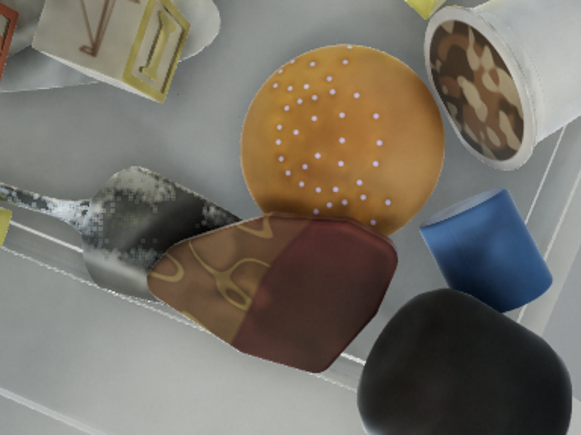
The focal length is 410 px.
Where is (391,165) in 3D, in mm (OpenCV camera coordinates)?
(31, -16, 128)

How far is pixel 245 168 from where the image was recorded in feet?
0.471

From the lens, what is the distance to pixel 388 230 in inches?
5.28

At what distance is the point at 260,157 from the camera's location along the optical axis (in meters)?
0.139

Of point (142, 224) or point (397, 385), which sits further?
point (142, 224)

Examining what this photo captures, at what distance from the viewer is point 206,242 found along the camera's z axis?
139mm

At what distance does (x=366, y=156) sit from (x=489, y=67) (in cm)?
4.1

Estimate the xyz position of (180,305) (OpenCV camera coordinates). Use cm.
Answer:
(-3.9, 3.1, 14.8)

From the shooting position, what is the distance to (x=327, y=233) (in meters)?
0.127

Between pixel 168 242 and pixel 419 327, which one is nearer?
pixel 419 327

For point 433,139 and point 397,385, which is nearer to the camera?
point 397,385

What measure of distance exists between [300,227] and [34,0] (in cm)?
12.1

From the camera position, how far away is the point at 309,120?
0.133m

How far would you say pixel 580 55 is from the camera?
9.9cm

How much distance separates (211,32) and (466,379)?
0.447 ft

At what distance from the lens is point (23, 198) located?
0.489 ft

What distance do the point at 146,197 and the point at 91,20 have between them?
5.9 cm
